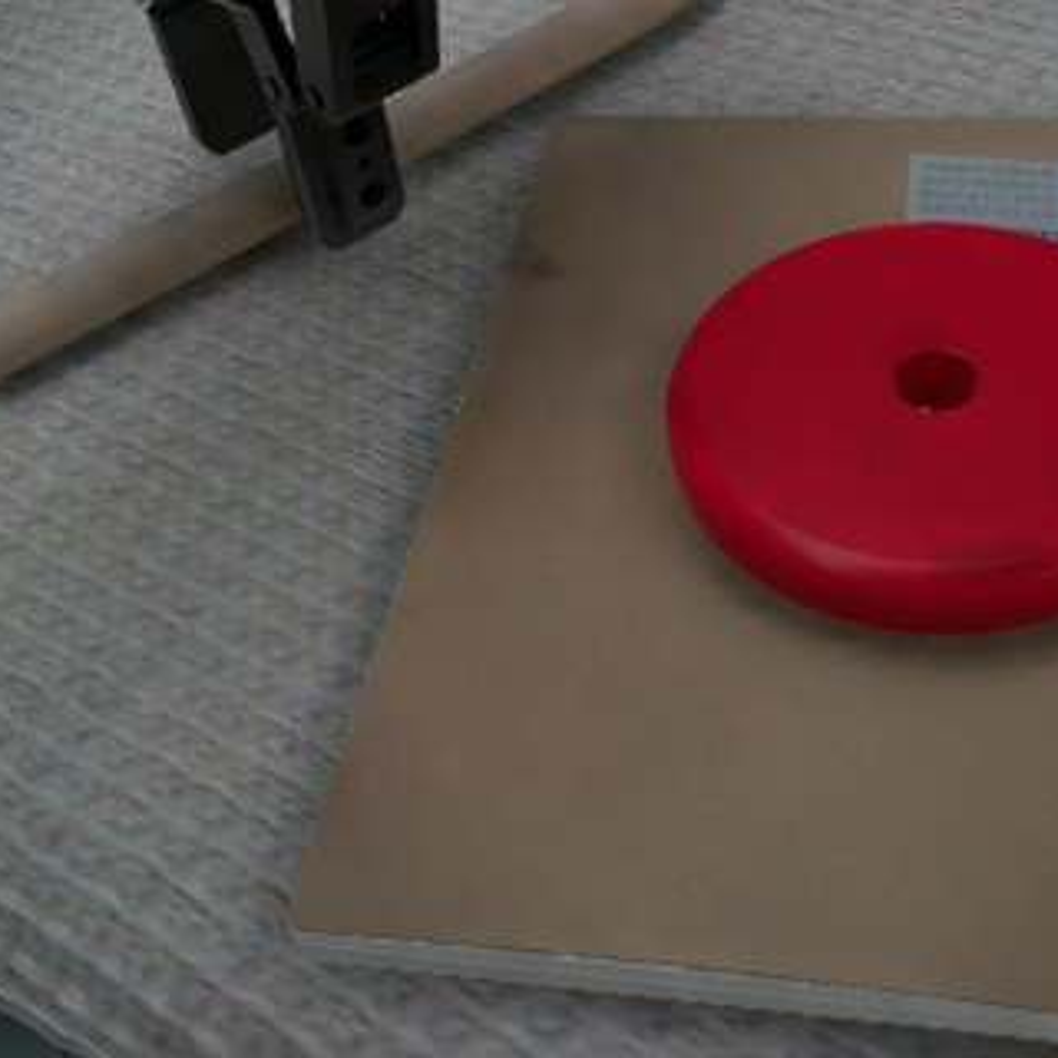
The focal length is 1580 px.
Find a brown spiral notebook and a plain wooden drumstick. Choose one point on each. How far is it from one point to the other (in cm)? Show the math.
Brown spiral notebook: pixel (1029, 854), depth ≈ 23.4 cm
Plain wooden drumstick: pixel (100, 272), depth ≈ 34.1 cm
Offset in the image plane ≈ 20.4 cm
Depth offset = 34.1 − 23.4 = 10.7 cm
Distance = √(offset in the image plane² + depth offset²) = √(20.4² + 10.7²) = 23.0 cm
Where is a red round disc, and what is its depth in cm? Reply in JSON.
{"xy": [967, 507], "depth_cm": 26.0}
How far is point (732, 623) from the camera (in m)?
0.267
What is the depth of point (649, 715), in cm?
25.5
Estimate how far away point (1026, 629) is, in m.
0.261
